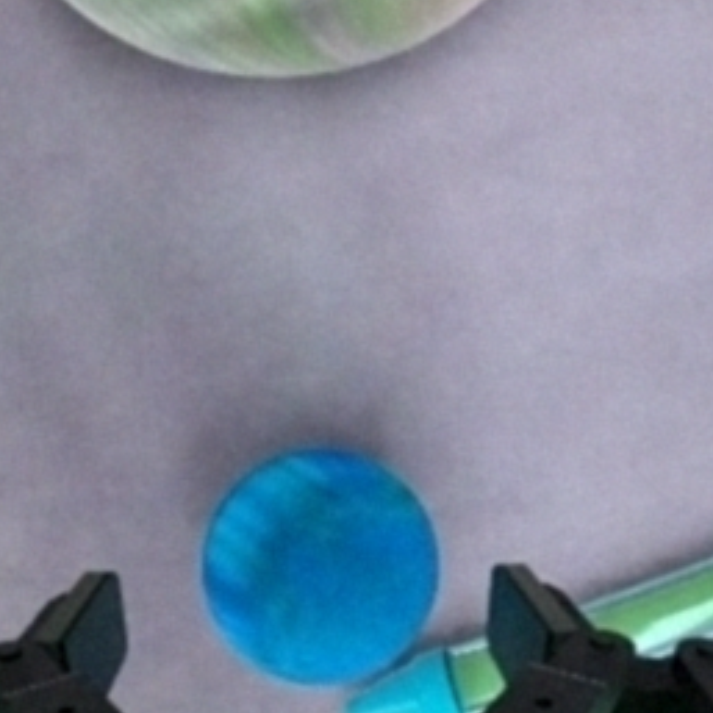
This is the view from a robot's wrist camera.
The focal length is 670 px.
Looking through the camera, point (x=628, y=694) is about 9.2 centimetres away.
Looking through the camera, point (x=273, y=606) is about 14.1 centimetres away.
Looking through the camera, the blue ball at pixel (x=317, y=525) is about 14.6 centimetres away.
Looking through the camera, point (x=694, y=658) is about 9.1 centimetres away.
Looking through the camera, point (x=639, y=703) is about 9.1 centimetres away.
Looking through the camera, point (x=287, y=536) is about 14.5 centimetres away.
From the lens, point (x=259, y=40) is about 11.4 centimetres away.
